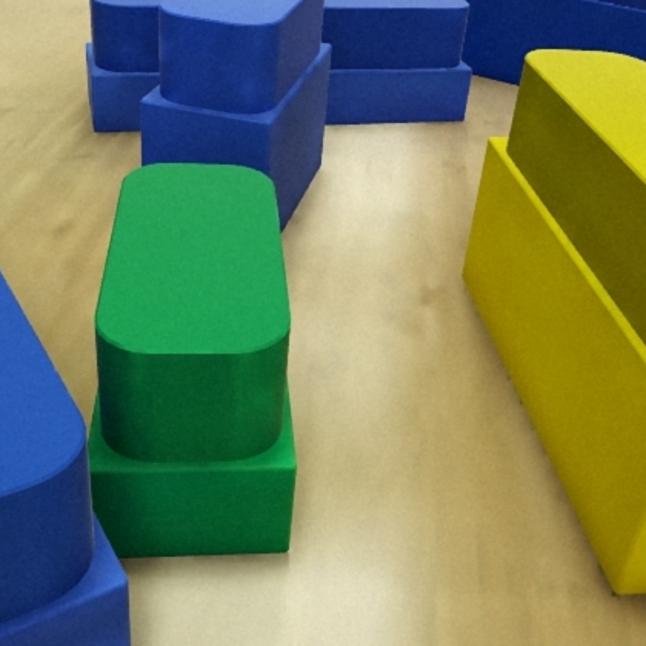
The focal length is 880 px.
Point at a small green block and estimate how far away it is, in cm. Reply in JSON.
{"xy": [225, 451], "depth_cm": 13.0}
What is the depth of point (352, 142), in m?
0.286
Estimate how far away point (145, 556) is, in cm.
13.7
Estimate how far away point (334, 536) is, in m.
0.145
